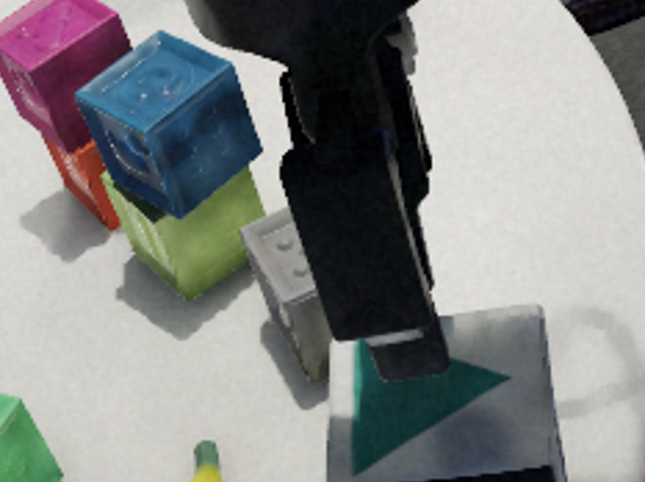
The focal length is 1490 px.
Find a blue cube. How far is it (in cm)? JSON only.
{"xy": [159, 134], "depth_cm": 64.6}
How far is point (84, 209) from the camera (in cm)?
78.7
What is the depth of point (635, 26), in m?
1.921
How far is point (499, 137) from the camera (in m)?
0.727
